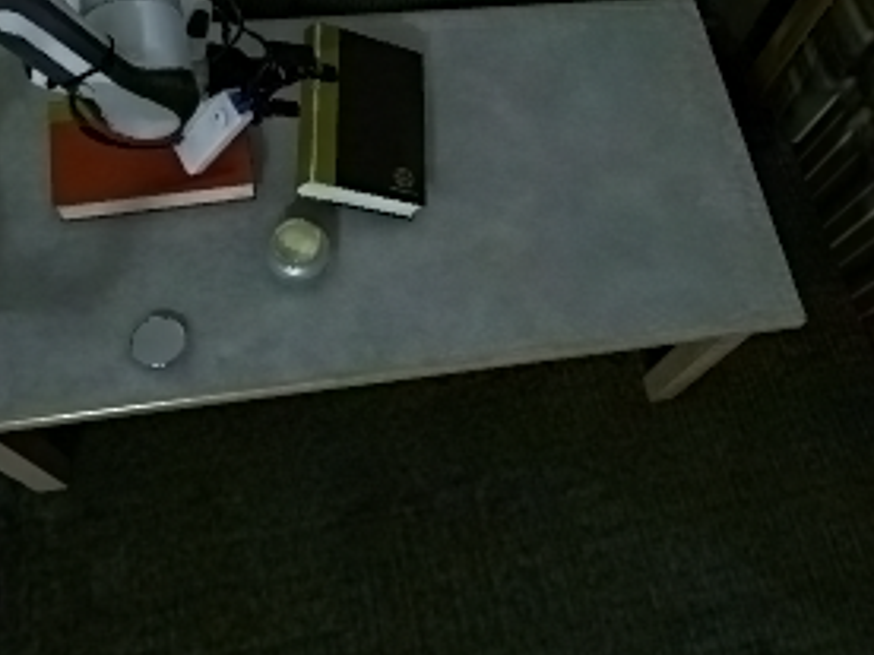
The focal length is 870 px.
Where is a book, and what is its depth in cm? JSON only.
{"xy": [381, 153], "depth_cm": 111.4}
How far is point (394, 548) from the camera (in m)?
1.41
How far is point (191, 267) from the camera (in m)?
1.09
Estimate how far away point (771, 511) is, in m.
1.50
